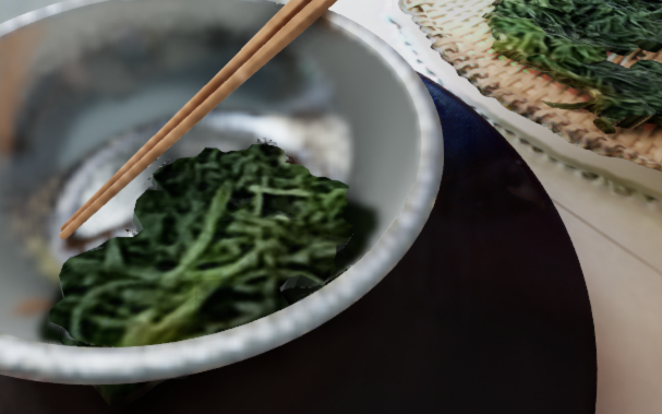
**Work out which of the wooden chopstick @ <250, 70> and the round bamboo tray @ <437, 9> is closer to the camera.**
The wooden chopstick

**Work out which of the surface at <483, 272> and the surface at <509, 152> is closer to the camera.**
The surface at <483, 272>

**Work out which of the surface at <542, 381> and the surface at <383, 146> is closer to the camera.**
The surface at <542, 381>

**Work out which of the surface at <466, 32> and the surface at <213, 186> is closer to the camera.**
The surface at <213, 186>

